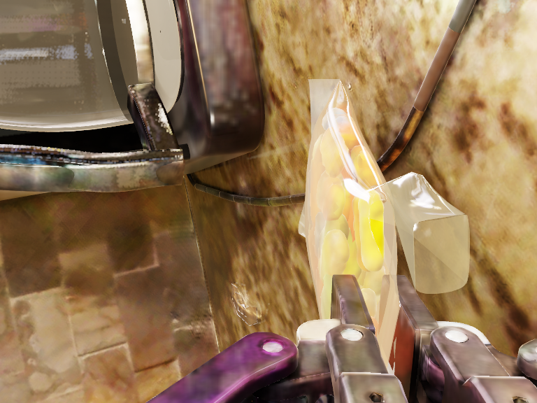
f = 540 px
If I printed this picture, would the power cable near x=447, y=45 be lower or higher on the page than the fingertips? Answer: higher
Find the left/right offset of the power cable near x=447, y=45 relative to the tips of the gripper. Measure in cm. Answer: right: 3.7 cm
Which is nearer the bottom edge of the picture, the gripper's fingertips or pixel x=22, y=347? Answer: pixel x=22, y=347
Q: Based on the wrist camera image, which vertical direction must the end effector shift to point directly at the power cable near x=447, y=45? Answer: up
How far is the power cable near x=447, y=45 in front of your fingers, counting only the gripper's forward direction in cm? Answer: 5.4 cm
